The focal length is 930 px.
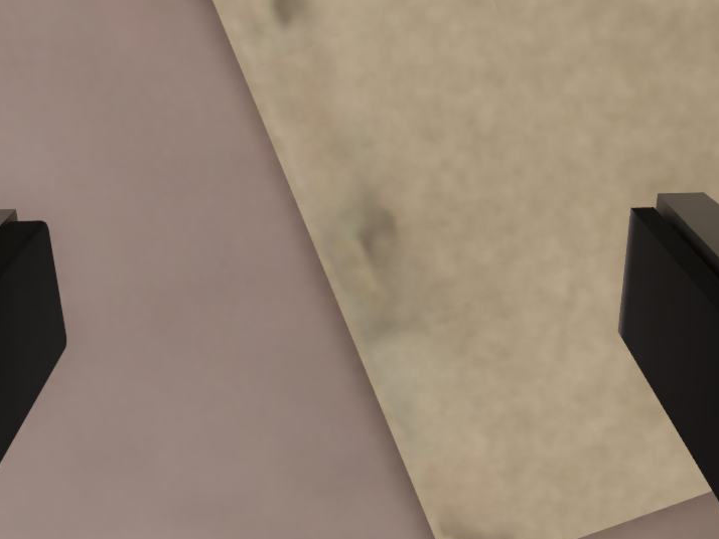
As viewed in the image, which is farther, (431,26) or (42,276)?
(431,26)

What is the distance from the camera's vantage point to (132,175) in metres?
0.136

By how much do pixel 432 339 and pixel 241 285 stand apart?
30 millimetres

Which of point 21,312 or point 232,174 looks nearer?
point 21,312

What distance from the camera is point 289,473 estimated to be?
0.146 m

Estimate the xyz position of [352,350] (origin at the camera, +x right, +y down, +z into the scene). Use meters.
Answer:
(-0.001, 0.012, 0.142)

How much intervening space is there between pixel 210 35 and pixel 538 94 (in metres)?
0.047

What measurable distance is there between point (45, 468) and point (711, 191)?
0.109 m

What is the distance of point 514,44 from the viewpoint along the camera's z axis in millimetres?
132

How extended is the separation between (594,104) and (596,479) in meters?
0.058

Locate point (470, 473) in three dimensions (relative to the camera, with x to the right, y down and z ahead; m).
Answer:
(0.017, 0.032, 0.145)

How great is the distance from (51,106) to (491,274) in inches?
2.69

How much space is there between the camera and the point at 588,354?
14.0 centimetres

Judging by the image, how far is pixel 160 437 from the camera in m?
0.145

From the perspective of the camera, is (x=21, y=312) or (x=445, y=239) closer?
(x=21, y=312)

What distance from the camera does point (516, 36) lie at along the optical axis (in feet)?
0.431

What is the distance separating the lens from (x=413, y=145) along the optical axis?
13.5cm

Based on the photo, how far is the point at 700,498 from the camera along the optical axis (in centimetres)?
14.8

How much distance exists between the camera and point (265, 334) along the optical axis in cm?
14.1

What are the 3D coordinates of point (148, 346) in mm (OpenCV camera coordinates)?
(-32, 12, 142)
